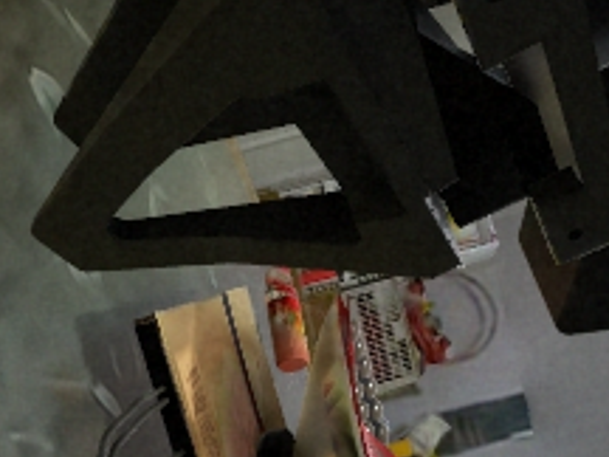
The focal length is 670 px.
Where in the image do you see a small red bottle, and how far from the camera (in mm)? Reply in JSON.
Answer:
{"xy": [297, 348], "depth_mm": 709}

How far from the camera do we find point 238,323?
533 mm

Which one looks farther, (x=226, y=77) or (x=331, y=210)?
(x=331, y=210)

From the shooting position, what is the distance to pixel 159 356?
0.355 m

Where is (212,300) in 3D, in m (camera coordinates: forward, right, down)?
(0.478, -0.065, 0.053)

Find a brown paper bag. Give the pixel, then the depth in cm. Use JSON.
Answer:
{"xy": [179, 348], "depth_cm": 37.6}

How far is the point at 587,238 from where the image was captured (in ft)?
0.349

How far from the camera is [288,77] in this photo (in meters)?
0.096

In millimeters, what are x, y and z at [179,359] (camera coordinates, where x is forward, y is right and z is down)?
(369, -69, 74)

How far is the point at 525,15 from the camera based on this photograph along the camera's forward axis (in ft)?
0.261

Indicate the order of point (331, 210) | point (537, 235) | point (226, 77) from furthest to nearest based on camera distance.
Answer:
point (537, 235)
point (331, 210)
point (226, 77)

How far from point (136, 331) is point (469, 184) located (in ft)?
0.885

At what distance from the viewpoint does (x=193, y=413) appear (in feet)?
1.191

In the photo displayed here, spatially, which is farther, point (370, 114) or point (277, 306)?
point (277, 306)

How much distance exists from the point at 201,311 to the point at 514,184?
342 millimetres

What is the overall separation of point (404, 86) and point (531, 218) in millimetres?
110

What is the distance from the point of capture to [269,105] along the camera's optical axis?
0.166m

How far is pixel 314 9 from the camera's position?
8.8 cm
